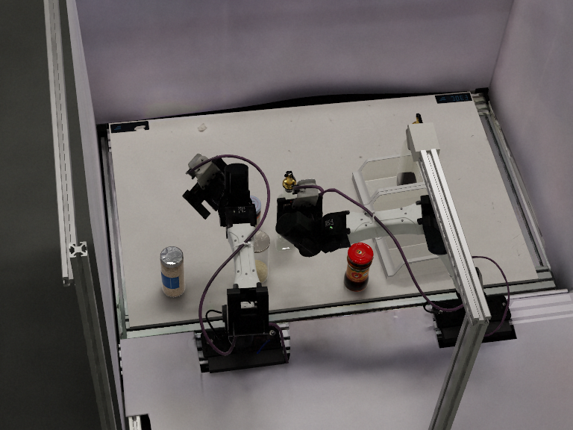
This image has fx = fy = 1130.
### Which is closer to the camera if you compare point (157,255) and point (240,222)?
Point (240,222).

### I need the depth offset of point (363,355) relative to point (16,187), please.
-4.0 feet.

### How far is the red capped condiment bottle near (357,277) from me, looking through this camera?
9.7 feet.

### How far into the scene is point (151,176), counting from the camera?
10.6 feet.

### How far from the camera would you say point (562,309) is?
9.9 feet.

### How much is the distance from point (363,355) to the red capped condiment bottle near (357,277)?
0.7 feet.

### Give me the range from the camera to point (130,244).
10.1 feet.

